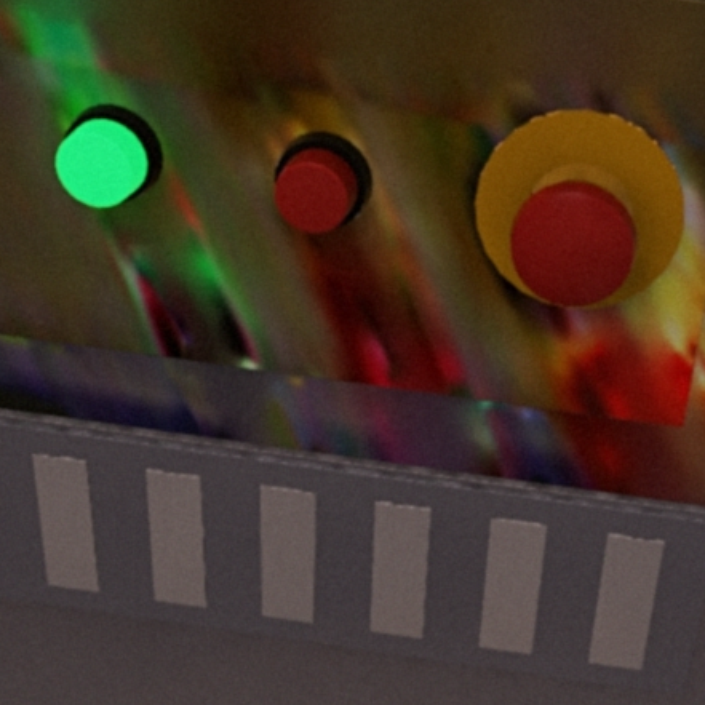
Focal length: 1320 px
**Question:** Would you say the red stop button at [314, 205] lies more than 200 millimeters from where the camera is?
**Answer:** yes

**Question:** What's the spatial distance between the red stop button at [314, 205] and the point at [573, 485]? (Unit: millimetres)
**Answer:** 150

**Question:** Is the point at [66, 459] located more distant from the camera compared to the green start button at [107, 168]?
**Answer:** yes

**Question:** what depth is the point at [400, 534] at
(Unit: millimetres)
**Answer:** 523

